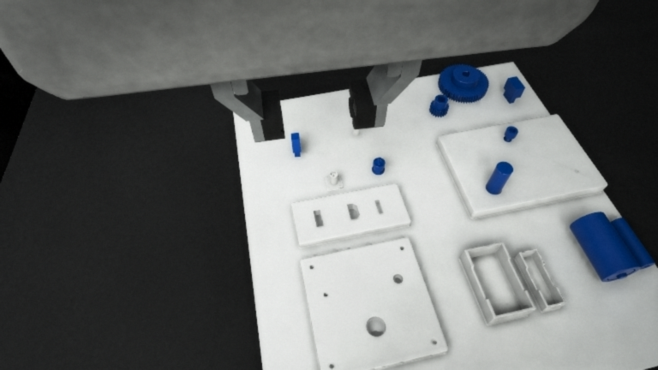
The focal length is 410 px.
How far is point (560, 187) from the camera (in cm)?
43.1
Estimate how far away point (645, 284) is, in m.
0.385
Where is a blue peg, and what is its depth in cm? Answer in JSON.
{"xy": [502, 167], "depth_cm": 40.3}
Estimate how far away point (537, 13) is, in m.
0.144
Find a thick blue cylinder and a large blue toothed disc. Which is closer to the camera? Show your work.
Thick blue cylinder: pixel (618, 260), depth ~ 36.5 cm
Large blue toothed disc: pixel (463, 81), depth ~ 51.1 cm
Depths: 36.5 < 51.1
Closer to the camera: thick blue cylinder
